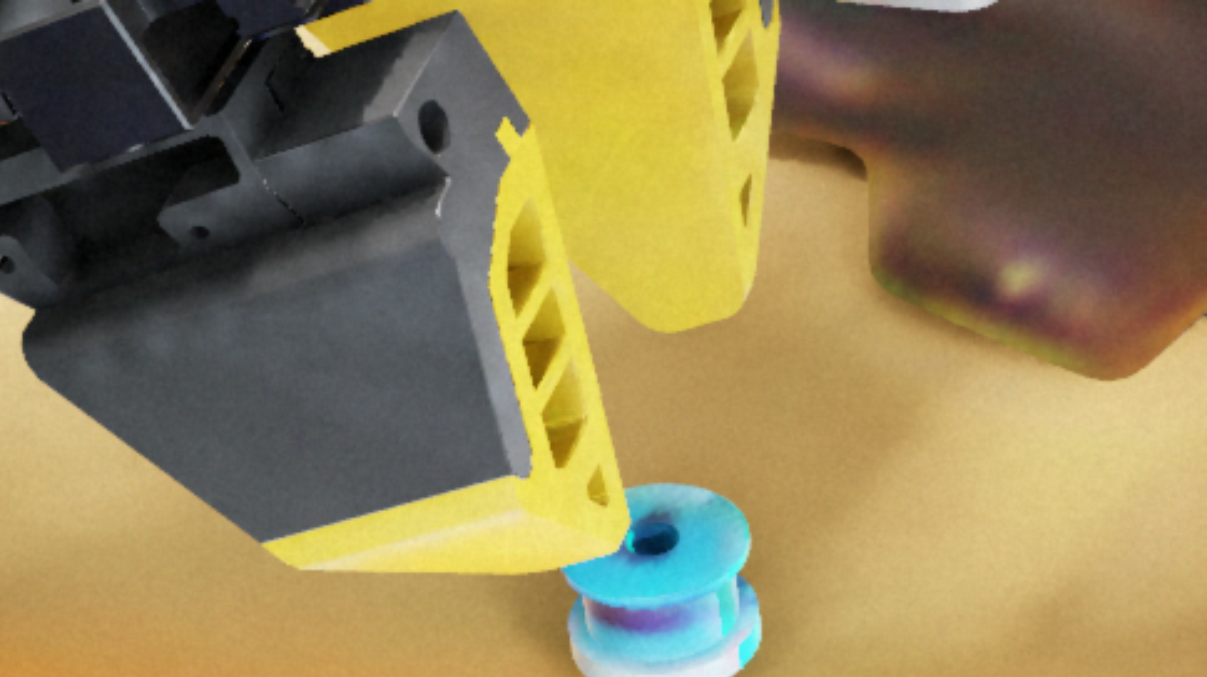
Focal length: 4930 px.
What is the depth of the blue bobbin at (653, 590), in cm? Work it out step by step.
Actual size ≈ 2.1 cm
Endpoints: (575, 601), (744, 579)
Apparent size = √((744 − 575)² + (601 − 579)²) = 170 px
Depth = focal length × actual size ÷ apparent size = 4930 × 2.1 ÷ 170 = 60.9 cm
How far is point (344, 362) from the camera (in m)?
0.537
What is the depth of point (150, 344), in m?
0.546
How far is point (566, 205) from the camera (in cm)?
61.0
